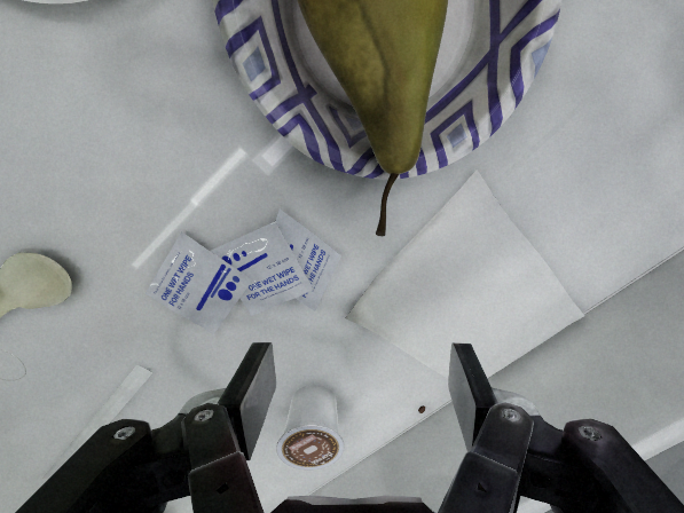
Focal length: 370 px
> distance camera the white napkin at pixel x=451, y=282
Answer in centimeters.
Roughly 26.4 centimetres from the viewpoint.
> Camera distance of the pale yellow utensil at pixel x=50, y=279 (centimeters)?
25.7 centimetres.
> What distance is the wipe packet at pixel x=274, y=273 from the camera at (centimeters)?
Looks like 25.5 centimetres.
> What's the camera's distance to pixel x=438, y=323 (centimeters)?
Somewhere near 28.0 centimetres.
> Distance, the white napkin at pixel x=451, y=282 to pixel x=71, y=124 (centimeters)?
My estimate is 24.8 centimetres.
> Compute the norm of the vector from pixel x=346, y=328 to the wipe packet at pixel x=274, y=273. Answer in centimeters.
About 7.1 centimetres.
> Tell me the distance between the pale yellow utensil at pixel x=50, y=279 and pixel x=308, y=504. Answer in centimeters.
~25.6 centimetres
